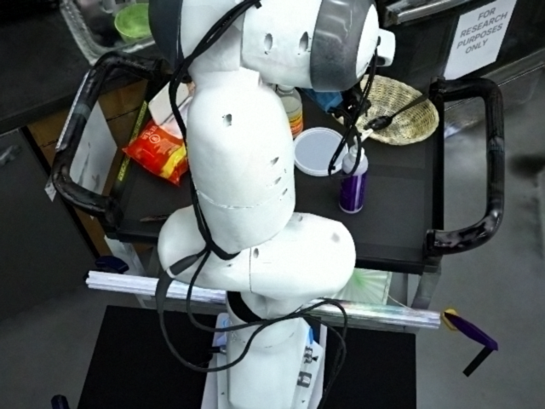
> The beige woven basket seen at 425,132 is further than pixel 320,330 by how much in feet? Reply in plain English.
Estimated 0.6 feet.
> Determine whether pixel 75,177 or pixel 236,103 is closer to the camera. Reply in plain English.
It's pixel 236,103.
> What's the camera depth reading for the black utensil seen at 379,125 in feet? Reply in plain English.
Estimated at 4.4 feet.
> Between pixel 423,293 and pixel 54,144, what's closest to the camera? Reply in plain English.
The closer one is pixel 423,293.
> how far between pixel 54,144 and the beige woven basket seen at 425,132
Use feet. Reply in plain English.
Looks like 2.9 feet.
